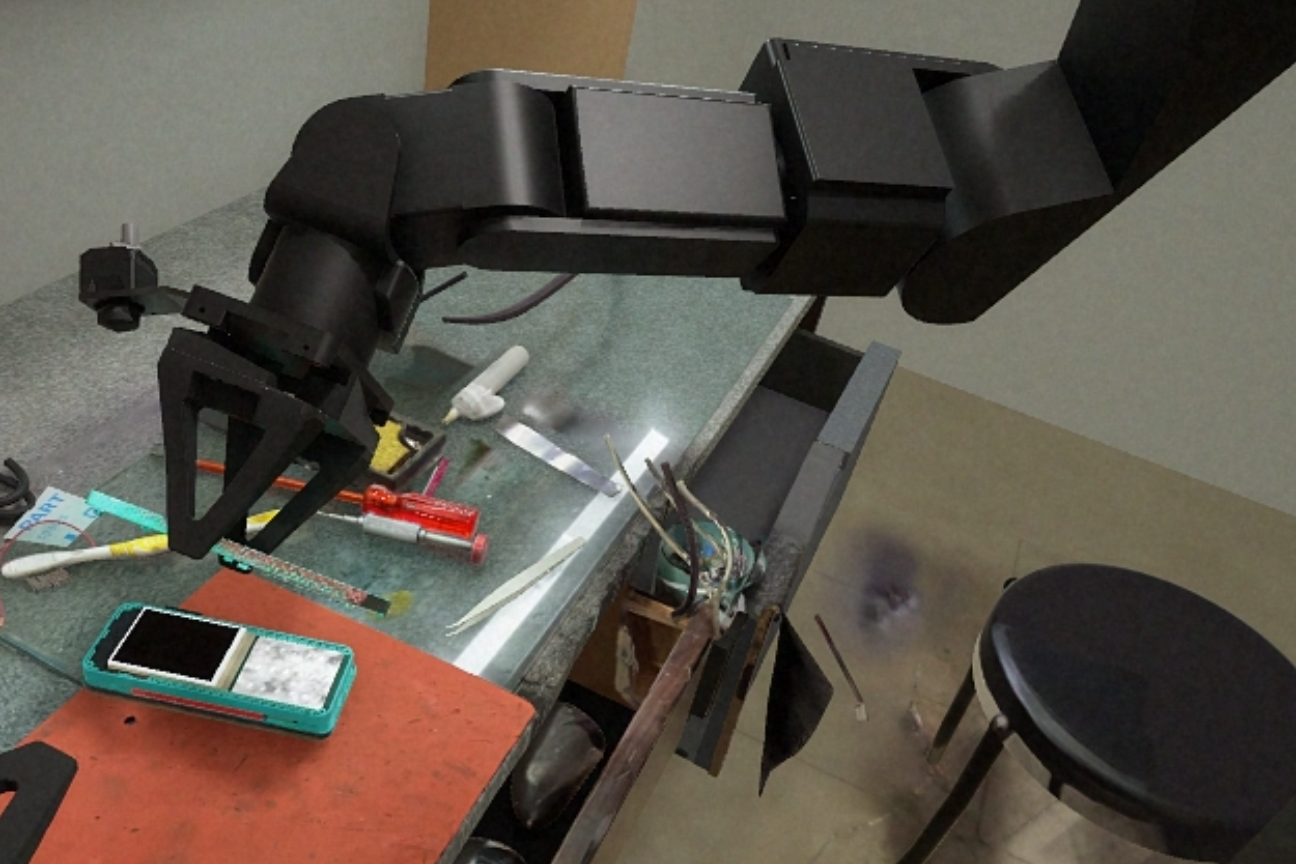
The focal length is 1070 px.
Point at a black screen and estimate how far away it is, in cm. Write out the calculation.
Location: (204, 653)
Edges: (126, 635), (230, 657)
Size in the image = sqrt((230 - 126)^2 + (657 - 635)^2) = 106 px
Real size ≈ 5.3 cm
Depth = focal length * real size / size in the image = 1070 * 5.3 / 106 = 53.5 cm
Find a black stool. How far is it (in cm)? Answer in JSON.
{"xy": [1178, 736], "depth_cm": 104.8}
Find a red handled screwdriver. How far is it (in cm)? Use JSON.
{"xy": [453, 519], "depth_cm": 66.0}
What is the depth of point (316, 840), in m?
0.496
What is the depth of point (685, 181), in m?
0.483
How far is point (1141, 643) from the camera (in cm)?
114.6
